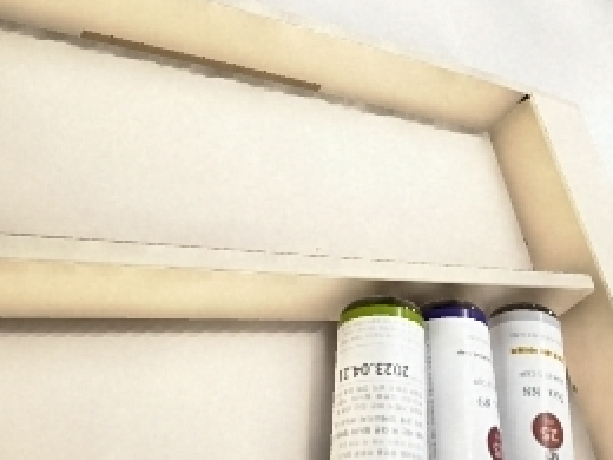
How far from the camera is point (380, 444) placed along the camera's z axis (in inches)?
5.36

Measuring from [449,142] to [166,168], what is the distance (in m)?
0.115

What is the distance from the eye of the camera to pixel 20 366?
0.137 meters

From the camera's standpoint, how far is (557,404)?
16.1cm

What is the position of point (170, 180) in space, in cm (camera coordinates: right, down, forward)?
(-3.7, -1.4, 17.4)

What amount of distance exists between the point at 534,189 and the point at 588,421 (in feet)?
0.285

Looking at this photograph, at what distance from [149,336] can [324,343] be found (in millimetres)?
47

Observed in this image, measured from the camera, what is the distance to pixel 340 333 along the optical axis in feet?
0.522

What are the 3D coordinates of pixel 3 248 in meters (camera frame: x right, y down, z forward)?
(-0.057, 0.003, 0.124)

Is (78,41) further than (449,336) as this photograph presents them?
Yes

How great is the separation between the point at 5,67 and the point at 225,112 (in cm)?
5.9

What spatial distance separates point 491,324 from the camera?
183 millimetres

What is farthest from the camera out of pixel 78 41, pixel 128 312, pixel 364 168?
pixel 364 168

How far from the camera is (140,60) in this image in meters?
0.190

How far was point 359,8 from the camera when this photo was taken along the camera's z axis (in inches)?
10.04

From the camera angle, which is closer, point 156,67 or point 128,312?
point 128,312

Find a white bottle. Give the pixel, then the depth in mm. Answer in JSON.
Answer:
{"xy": [390, 371], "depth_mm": 145}

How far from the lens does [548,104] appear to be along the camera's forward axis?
235mm
